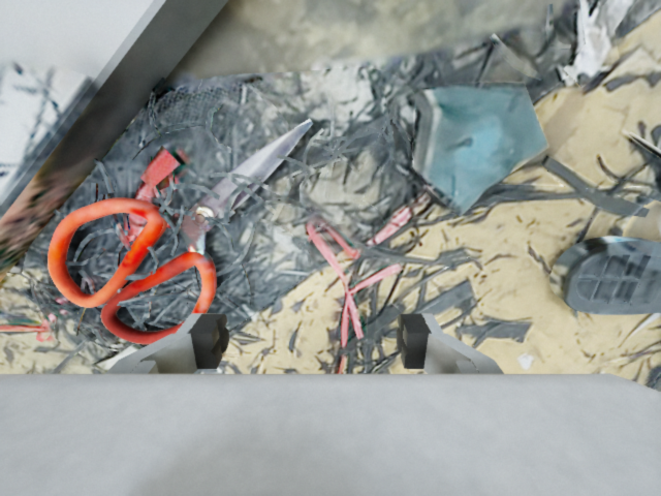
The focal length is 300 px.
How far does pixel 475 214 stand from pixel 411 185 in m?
0.062

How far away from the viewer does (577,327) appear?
0.956 ft

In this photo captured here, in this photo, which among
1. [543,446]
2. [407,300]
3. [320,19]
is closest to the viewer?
[543,446]

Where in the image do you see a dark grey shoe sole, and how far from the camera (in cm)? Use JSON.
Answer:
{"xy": [632, 283], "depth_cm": 26.1}

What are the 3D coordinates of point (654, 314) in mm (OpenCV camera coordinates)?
(313, 64, 291)

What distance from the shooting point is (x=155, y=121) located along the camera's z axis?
0.217m

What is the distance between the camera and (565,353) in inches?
11.83

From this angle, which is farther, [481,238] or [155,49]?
[481,238]

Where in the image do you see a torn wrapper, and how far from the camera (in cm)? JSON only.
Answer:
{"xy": [591, 53], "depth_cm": 21.7}

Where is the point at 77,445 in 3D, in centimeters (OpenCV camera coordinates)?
(-5.6, 4.4, 6.6)

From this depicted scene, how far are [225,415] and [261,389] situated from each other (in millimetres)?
11

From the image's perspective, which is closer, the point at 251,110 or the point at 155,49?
the point at 155,49

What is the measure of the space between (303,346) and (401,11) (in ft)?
0.907

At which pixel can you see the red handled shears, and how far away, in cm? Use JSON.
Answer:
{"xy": [106, 207], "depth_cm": 21.3}

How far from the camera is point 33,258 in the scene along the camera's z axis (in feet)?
0.799

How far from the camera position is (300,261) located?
0.256 m

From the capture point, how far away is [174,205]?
227mm

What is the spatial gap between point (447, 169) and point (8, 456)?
0.809 feet

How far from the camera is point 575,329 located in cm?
29.2

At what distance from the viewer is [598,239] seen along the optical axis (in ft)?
0.825
